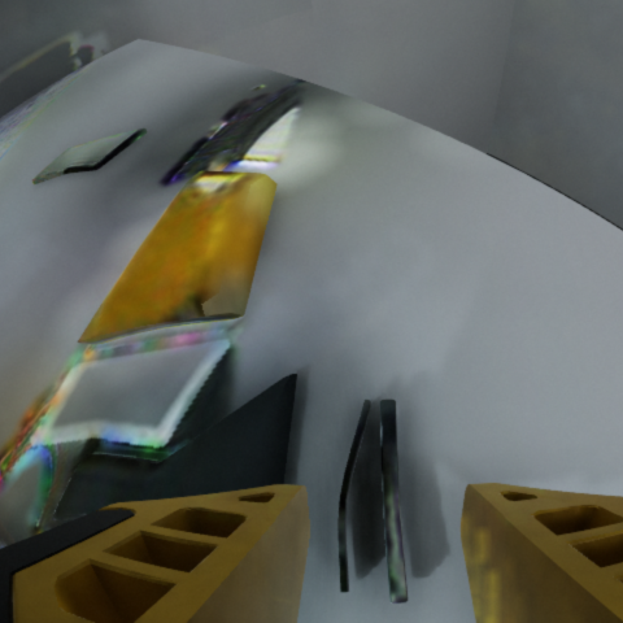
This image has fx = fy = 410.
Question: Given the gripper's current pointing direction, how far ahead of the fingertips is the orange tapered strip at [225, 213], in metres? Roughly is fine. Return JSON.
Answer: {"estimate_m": 0.09}

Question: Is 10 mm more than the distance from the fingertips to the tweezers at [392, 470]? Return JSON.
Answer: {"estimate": false}

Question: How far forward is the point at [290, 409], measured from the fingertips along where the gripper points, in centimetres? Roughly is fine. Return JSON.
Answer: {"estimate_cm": 5}

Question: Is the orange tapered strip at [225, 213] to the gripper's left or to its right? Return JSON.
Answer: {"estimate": "left"}

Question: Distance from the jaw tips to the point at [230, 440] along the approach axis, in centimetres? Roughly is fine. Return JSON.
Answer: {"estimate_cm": 3}

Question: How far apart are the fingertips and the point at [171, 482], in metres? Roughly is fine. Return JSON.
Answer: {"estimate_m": 0.07}

